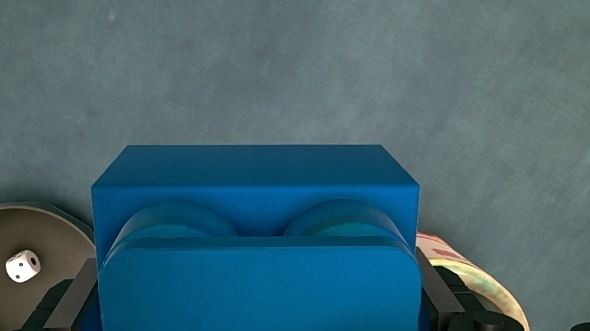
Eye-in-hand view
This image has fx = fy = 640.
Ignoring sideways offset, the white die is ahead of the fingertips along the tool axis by fifteen centimetres.
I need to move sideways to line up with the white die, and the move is eleven centimetres left.
